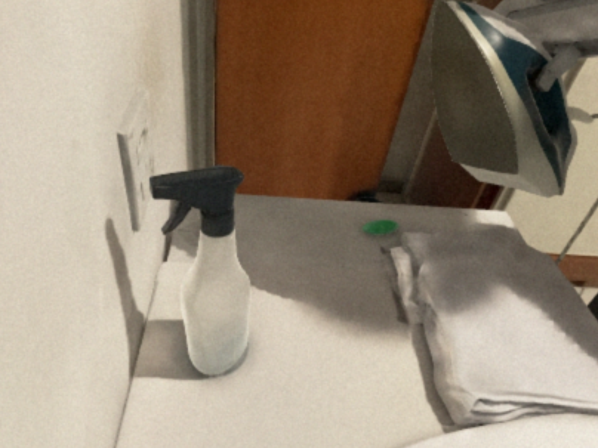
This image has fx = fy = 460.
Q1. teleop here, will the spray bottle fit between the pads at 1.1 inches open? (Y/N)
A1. N

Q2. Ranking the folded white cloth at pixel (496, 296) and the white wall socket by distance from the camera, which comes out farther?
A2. folded white cloth

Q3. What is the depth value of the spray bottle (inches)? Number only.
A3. 17.6

